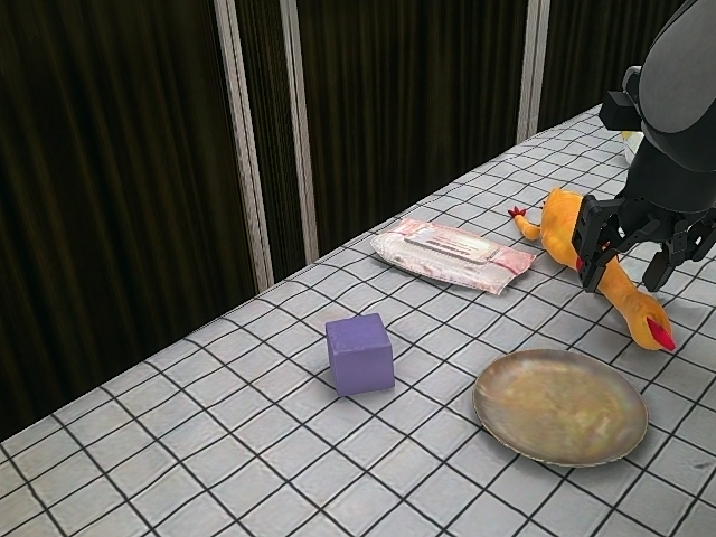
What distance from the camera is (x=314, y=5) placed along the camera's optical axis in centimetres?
129.6

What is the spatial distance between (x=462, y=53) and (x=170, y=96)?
2.379 ft

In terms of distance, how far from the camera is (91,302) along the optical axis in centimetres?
85.0

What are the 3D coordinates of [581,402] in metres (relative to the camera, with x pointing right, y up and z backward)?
(0.184, -0.110, -0.539)

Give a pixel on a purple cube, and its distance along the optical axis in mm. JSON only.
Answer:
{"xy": [370, 358], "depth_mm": 549}

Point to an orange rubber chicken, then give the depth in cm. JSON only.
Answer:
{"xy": [641, 322], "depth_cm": 57.6}

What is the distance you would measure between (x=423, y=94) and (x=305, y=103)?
0.823ft

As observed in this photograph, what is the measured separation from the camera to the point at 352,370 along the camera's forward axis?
0.552 m

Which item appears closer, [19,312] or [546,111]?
[19,312]

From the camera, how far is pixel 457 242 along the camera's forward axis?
2.429 ft

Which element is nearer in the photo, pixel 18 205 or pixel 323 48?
pixel 18 205

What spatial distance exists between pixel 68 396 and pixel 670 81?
2.696 feet

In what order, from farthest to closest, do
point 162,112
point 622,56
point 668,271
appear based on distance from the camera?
point 622,56, point 162,112, point 668,271

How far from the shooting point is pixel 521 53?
1325 mm

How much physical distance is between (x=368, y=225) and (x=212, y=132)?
0.741 meters

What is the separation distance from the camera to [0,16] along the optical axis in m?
0.659

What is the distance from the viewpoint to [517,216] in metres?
0.818

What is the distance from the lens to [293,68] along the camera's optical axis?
1342 mm

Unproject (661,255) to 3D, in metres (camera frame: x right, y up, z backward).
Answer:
(0.293, 0.012, -0.631)
